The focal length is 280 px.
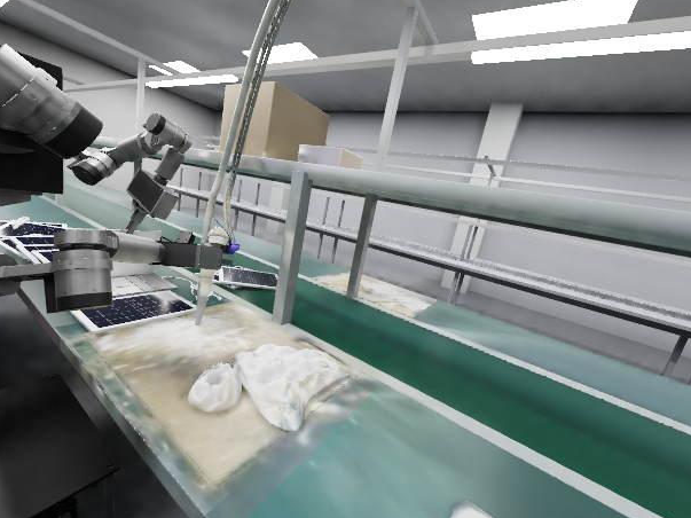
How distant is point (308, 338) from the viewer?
28.65 inches

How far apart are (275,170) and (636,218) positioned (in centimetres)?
72.0

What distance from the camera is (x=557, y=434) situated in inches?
21.70

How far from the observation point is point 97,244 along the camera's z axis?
370 mm

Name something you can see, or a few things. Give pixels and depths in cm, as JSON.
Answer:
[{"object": "marbled flat sheet", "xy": [399, 299], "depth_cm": 121.3}, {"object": "hose", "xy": [238, 114], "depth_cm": 65.7}, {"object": "worn cardboard mat", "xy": [141, 365], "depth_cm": 51.0}, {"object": "green conveyor belt", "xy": [678, 477], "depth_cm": 50.3}, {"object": "solar panel", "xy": [244, 274], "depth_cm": 106.0}, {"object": "white crumpled mound", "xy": [292, 371], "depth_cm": 54.7}]

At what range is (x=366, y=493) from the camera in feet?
1.186

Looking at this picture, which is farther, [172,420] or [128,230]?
[128,230]

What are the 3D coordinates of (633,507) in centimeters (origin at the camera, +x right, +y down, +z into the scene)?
(43.1, 37.2, 42.0)

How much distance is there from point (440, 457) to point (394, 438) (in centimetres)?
7.4

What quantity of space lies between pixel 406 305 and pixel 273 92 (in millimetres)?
868

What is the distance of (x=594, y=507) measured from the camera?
1.340 ft

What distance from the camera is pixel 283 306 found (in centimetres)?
75.9

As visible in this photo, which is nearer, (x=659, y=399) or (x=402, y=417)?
(x=402, y=417)

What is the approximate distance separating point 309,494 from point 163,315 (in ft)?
1.745

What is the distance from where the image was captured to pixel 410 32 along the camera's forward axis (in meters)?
0.946

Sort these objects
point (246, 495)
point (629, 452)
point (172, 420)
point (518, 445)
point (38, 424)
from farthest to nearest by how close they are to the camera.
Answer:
point (38, 424)
point (629, 452)
point (518, 445)
point (172, 420)
point (246, 495)

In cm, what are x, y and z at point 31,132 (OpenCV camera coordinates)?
(-39.0, -15.7, 35.6)

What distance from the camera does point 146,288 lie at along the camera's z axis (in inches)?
32.52
